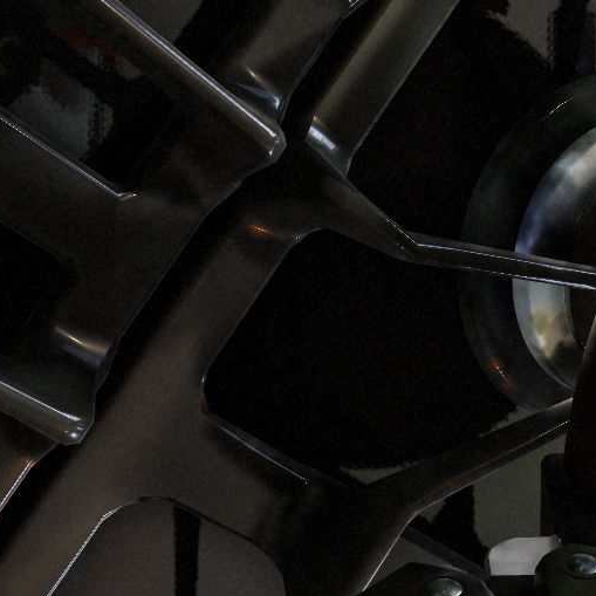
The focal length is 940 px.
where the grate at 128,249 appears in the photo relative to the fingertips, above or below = above
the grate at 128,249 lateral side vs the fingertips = left
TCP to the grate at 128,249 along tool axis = 0.040 metres
